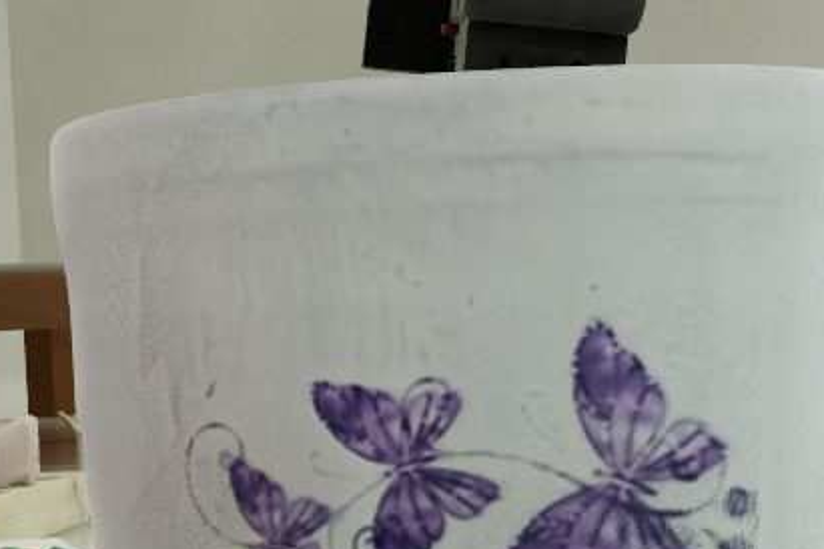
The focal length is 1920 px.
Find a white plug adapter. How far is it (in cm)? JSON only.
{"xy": [9, 453], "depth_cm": 134.8}
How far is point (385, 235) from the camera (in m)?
0.46
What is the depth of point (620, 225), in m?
0.46
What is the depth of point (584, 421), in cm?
46.1
